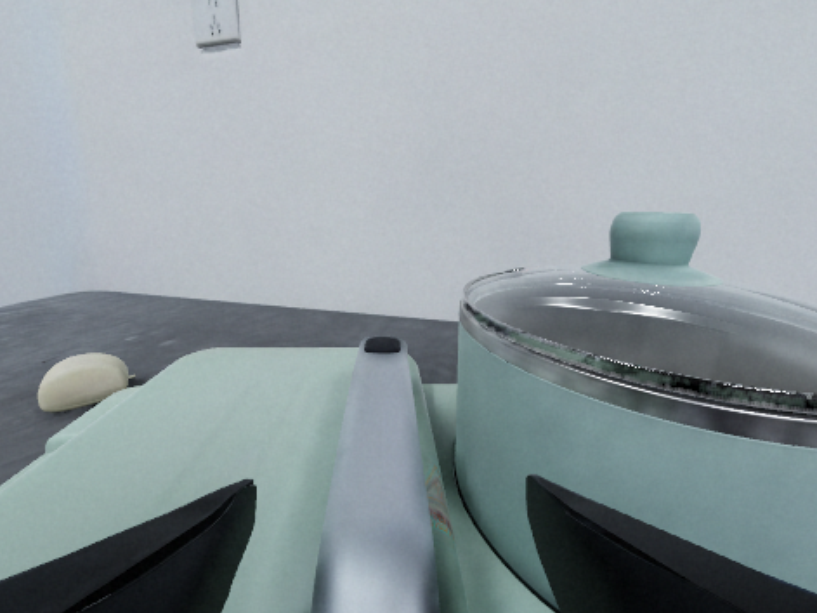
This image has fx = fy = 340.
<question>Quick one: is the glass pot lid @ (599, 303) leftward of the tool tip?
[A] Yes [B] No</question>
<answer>[B] No</answer>
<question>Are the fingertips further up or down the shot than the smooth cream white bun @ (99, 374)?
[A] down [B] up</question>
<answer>[A] down</answer>
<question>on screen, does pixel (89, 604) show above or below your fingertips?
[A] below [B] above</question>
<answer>[A] below</answer>
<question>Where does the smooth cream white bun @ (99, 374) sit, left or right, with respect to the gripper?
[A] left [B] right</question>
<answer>[A] left</answer>
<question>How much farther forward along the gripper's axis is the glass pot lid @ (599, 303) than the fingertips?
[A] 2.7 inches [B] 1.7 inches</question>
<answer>[B] 1.7 inches</answer>
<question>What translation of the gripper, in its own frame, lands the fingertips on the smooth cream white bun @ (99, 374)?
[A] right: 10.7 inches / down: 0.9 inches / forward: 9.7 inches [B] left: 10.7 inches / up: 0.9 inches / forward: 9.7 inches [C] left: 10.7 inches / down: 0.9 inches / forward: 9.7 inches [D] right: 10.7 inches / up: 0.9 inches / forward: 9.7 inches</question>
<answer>[C] left: 10.7 inches / down: 0.9 inches / forward: 9.7 inches</answer>
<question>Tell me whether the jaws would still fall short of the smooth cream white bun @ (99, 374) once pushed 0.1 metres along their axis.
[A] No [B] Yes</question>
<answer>[B] Yes</answer>
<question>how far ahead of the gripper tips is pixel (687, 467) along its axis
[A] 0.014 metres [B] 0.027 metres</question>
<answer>[A] 0.014 metres</answer>
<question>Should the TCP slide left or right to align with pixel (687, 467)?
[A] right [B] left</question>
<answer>[A] right</answer>
